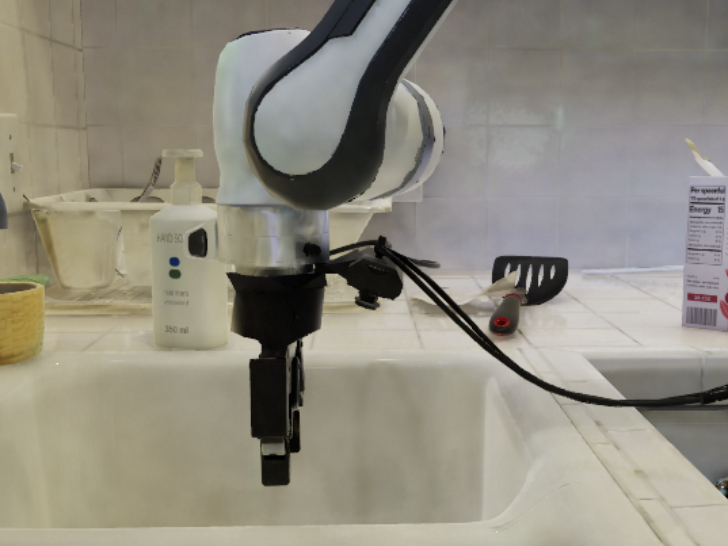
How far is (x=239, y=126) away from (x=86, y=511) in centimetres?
43.5

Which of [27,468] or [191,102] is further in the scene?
[191,102]

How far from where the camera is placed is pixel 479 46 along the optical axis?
5.180 ft

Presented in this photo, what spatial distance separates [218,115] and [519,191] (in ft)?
2.900

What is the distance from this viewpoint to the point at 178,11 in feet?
5.164

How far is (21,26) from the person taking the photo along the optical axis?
1304 mm

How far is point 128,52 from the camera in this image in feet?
5.187

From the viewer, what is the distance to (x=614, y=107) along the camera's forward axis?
5.216 feet

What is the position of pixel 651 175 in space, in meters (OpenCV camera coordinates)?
(0.449, -0.153, 1.602)

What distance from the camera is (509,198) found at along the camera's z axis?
160.7 cm

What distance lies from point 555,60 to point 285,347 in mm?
937

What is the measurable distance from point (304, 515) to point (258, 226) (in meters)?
0.348

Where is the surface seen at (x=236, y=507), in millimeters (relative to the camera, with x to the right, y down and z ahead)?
(-124, 228, 1002)

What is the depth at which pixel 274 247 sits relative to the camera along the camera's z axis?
0.787m

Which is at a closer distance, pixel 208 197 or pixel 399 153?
pixel 399 153

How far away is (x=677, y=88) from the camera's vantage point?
1586 millimetres
